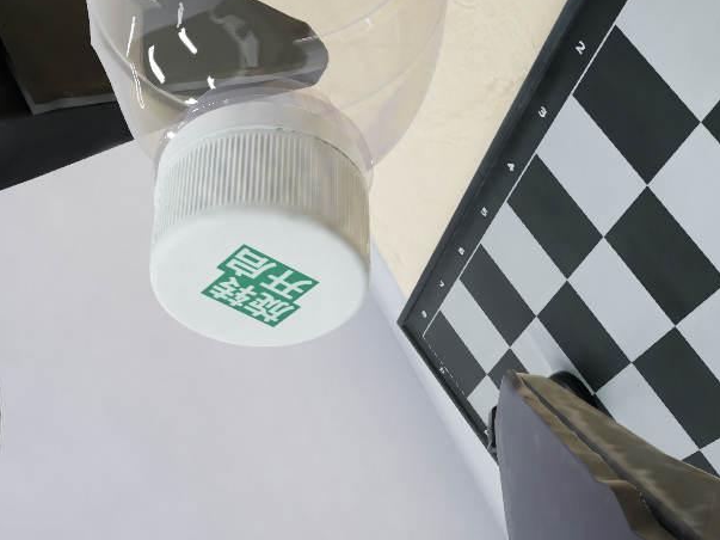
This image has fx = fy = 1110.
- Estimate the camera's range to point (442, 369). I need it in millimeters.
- around 533 millimeters
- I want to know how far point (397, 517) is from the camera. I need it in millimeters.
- around 628 millimeters
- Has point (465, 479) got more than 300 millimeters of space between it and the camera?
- yes
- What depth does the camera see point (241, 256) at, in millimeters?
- around 143 millimeters
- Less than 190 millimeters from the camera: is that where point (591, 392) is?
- no
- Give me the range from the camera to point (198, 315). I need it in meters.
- around 0.153 meters
